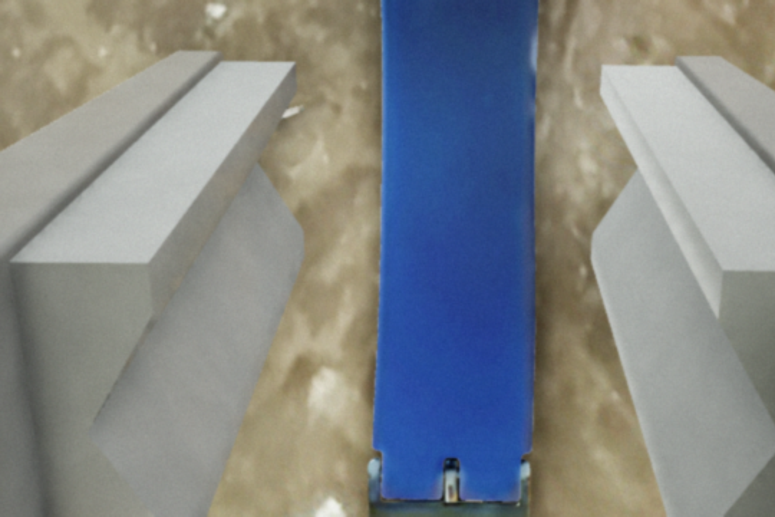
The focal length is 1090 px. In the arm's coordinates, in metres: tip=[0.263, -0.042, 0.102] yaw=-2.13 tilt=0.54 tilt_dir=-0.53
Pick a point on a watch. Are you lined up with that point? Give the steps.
Watch: at (457, 134)
Where the gripper would land: (450, 189)
Gap right in the image ≈ 0.001 m
Gap up in the image ≈ 0.006 m
Image right, in the arm's axes = (cos(yaw), sin(yaw)) = (cos(-2.13), sin(-2.13)) = (-0.531, -0.848)
Image up, in the arm's axes = (-sin(yaw), cos(yaw)) = (0.848, -0.531)
Move = gap right · image right + gap up · image up = 0.001 · (-0.531, -0.848) + 0.006 · (0.848, -0.531) = (0.005, -0.004) m
Target = tip + move = (0.263, -0.042) + (0.005, -0.004) = (0.268, -0.046) m
Distance to move = √(0.005² + (-0.004)²) = 0.006 m
Lined up (within 0.02 m)? 0.006 < 0.02, so yes
